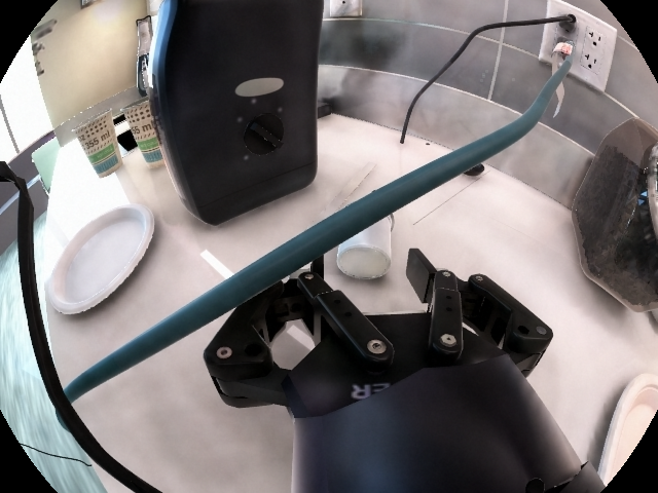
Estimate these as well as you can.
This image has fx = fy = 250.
Operator: How far away from the viewer does the patterned paper cup at (101, 124) sit in inches?
Robot: The patterned paper cup at (101, 124) sits 11 in from the camera.
Operator: When you look at this photo, can you tell me which of the two, pixel (263, 69) or pixel (262, 207), is positioned farther away from the camera that took it?
Robot: Between pixel (263, 69) and pixel (262, 207), the object deeper in the scene is pixel (262, 207).
Operator: Which object has the greater depth, pixel (475, 134) or the small white plate at (98, 275)?
Robot: Between pixel (475, 134) and the small white plate at (98, 275), the one lying at greater depth is pixel (475, 134).
Operator: Find the distance between the black power cable at (495, 26) and the camera. Use inches.
Robot: From the look of it, the black power cable at (495, 26) is 7 in from the camera.
